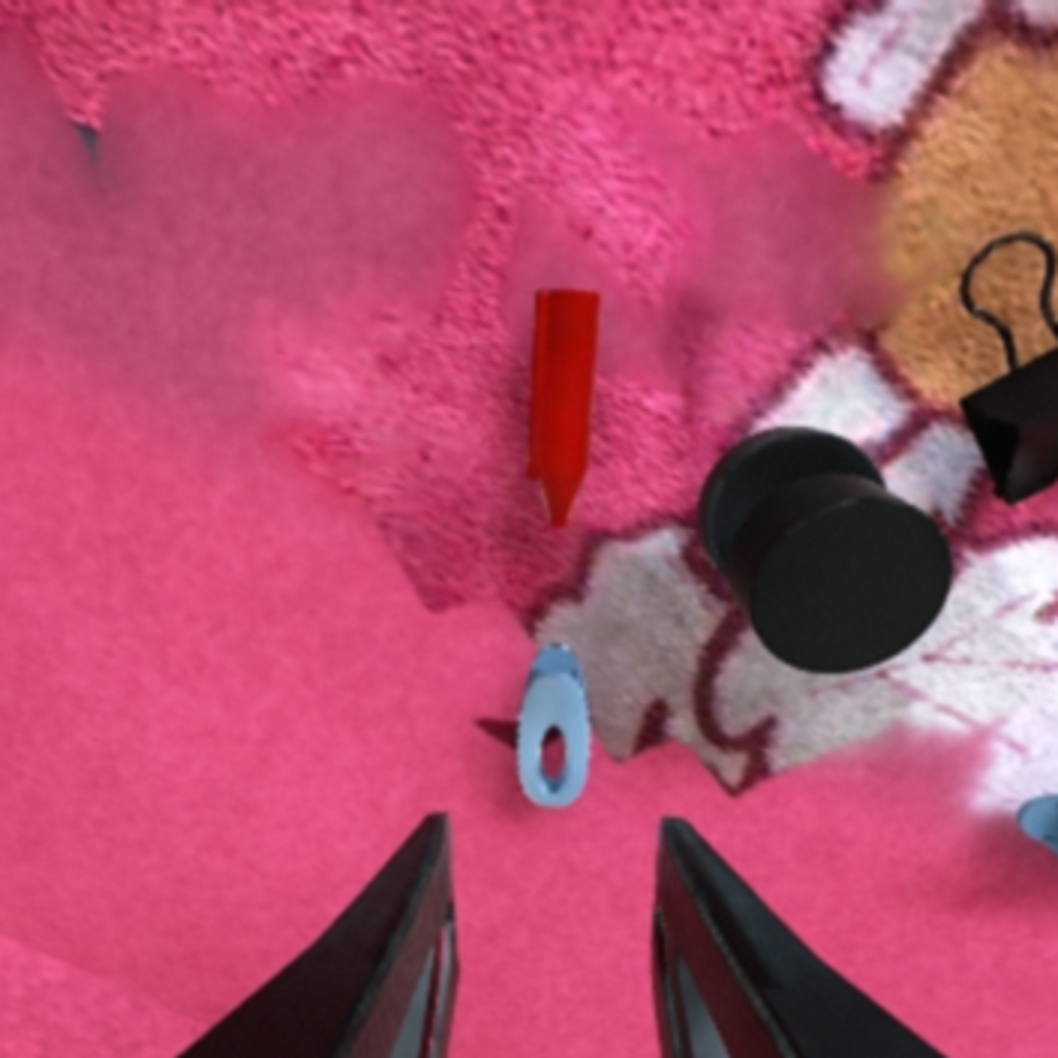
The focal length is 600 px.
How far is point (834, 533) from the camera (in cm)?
9.0
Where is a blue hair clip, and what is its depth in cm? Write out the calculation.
Location: (557, 665)
Opposite edges: (553, 643), (553, 804)
Size in the image = 804 - 643 = 161 px
True size ~ 3.5 cm
Distance from the camera = focal length * true size / size in the image = 600 * 3.5 / 161 = 13.0 cm
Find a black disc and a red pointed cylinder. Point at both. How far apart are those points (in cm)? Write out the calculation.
Black disc: at (855, 560), depth ~ 9.2 cm
Red pointed cylinder: at (569, 377), depth ~ 9.9 cm
Offset across the image ~ 5.2 cm
Depth offset = 9.9 - 9.2 = 0.7 cm
Total distance = sqrt(offset across the image**2 + depth offset**2) = sqrt(5.2**2 + 0.7**2) = 5.2 cm
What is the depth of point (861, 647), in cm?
9.8
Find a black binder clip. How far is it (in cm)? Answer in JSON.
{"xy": [1035, 419], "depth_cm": 9.1}
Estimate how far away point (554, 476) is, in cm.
10.4
